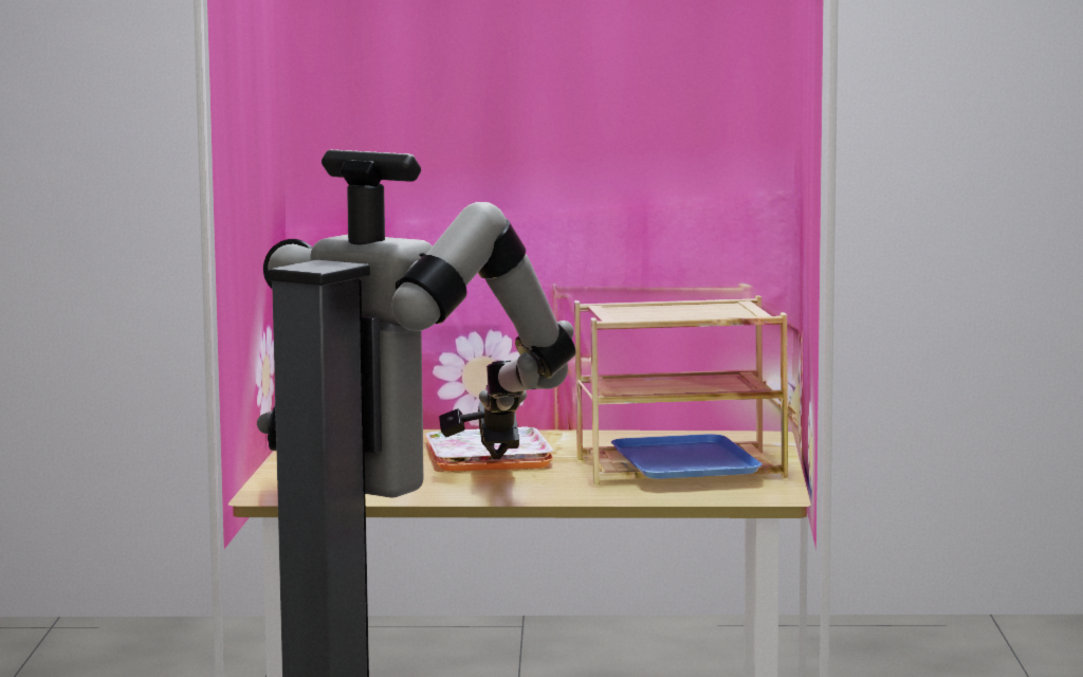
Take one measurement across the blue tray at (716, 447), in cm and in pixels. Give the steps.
Real size: about 23.4 cm
Opposite edges: (627, 459), (748, 453)
Size in pixels = sqrt((748 - 627)^2 + (459 - 453)^2) = 121 px
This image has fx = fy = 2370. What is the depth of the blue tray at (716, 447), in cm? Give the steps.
Depth = focal length * real size / size in pixels = 2370 * 23.4 / 121 = 458.3 cm
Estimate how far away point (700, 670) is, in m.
5.639
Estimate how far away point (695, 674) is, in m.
5.607
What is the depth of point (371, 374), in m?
3.785
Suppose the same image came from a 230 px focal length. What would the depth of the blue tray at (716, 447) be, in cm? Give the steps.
Depth = focal length * real size / size in pixels = 230 * 23.4 / 121 = 44.5 cm
